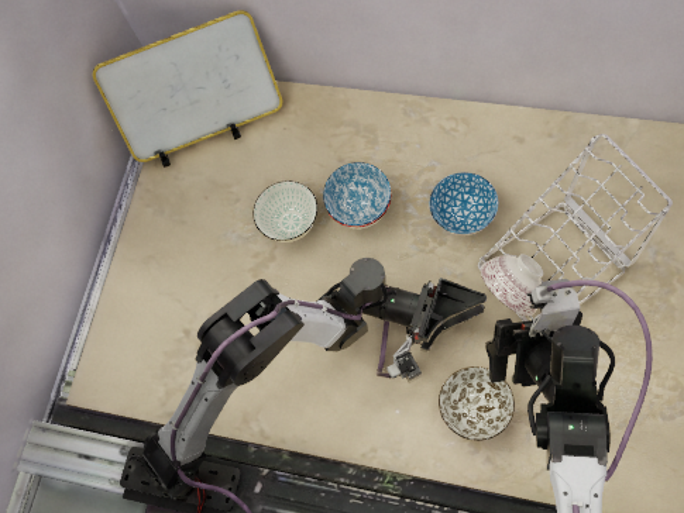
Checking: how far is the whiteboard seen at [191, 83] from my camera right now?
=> From the lens, the whiteboard seen at [191, 83] is about 1.70 metres away.
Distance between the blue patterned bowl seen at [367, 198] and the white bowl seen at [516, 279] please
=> The distance from the blue patterned bowl seen at [367, 198] to the white bowl seen at [516, 279] is 0.33 metres.
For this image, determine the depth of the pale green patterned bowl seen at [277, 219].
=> The pale green patterned bowl seen at [277, 219] sits 1.68 metres from the camera.
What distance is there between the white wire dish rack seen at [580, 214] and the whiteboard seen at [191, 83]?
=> Measured point to point, the white wire dish rack seen at [580, 214] and the whiteboard seen at [191, 83] are 0.74 metres apart.
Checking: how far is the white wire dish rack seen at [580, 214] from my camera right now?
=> The depth at the white wire dish rack seen at [580, 214] is 1.60 metres.
